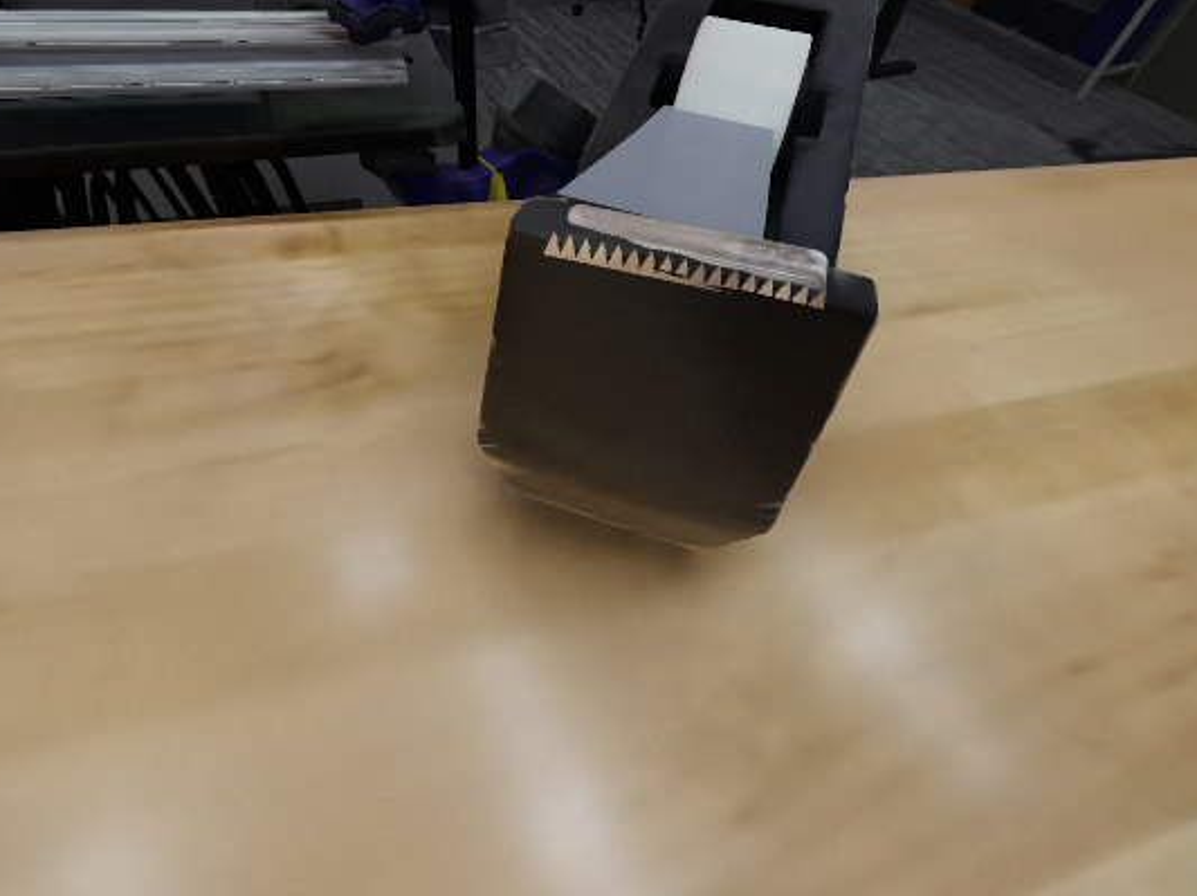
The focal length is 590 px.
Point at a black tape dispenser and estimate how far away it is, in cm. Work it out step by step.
Location: (688, 322)
Opposite edges: (507, 233), (875, 287)
Size in pixels = sqrt((875 - 507)**2 + (287 - 233)**2) = 372 px
Real size ~ 3.3 cm
Distance from the camera = focal length * real size / size in pixels = 590 * 3.3 / 372 = 5.2 cm
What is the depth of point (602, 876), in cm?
7.9
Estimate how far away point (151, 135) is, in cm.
28.1
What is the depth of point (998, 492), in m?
0.125
